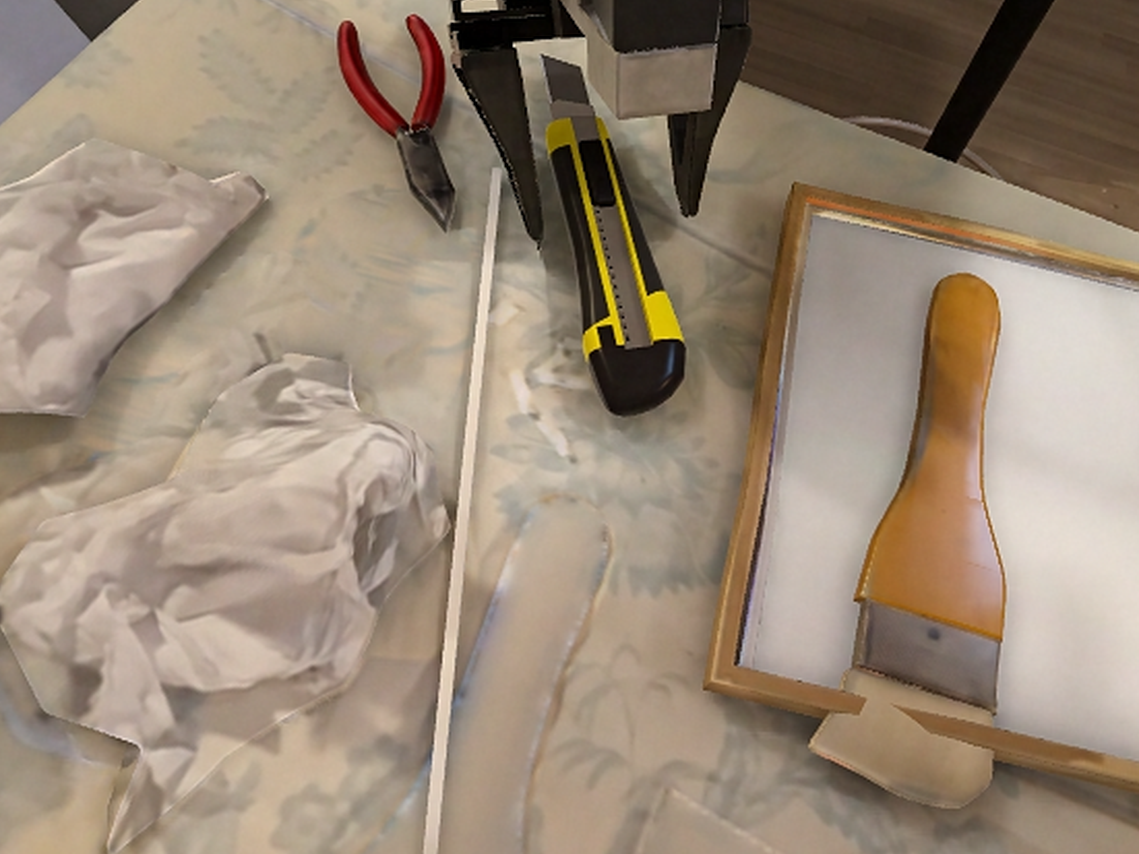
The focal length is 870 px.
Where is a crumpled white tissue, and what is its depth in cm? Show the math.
Pixel: (110, 621)
Opposite edges: (150, 488), (310, 704)
Span in the image = sqrt((310 - 150)^2 + (704 - 488)^2) = 269 px
Physical span: about 8.5 cm
Distance = focal length * physical span / span in the image = 870 * 8.5 / 269 = 27.5 cm
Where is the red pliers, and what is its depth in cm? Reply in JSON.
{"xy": [412, 149], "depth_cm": 36.6}
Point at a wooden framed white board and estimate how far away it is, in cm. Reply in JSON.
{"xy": [726, 635], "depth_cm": 27.9}
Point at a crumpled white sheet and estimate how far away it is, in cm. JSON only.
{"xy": [23, 290], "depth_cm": 28.8}
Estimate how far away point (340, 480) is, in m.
0.251
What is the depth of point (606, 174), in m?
0.358
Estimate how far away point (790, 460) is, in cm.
31.7
